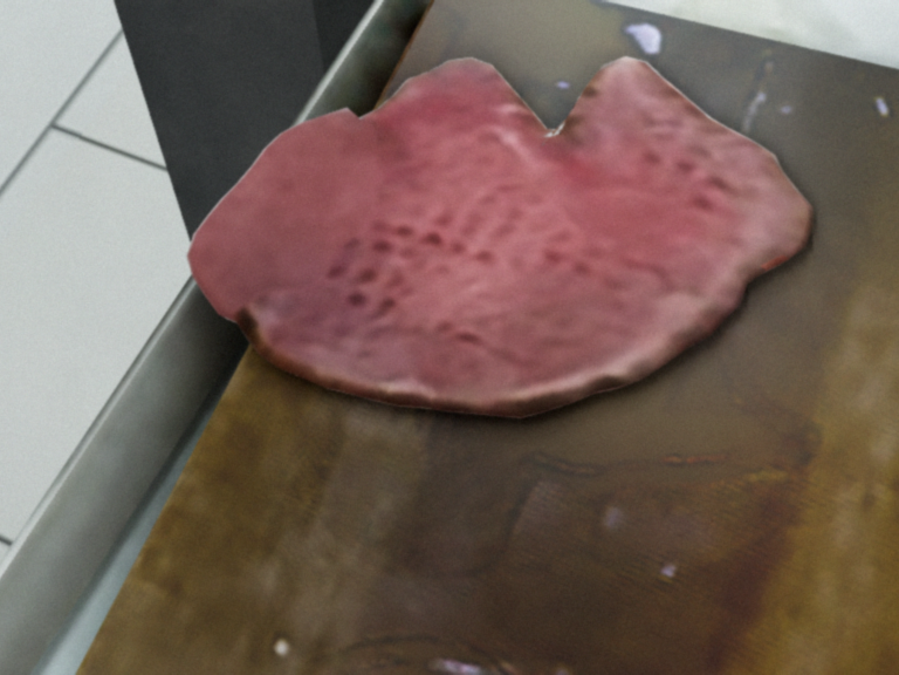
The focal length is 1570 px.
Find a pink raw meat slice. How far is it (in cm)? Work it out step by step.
Pixel: (556, 295)
Endpoints: (250, 343), (745, 136)
Size in pixels = sqrt((745 - 250)**2 + (343 - 136)**2) = 537 px
Real size ~ 15.9 cm
Distance from the camera = focal length * real size / size in pixels = 1570 * 15.9 / 537 = 46.5 cm
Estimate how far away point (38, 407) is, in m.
1.51
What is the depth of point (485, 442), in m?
0.43
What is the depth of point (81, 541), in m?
0.45
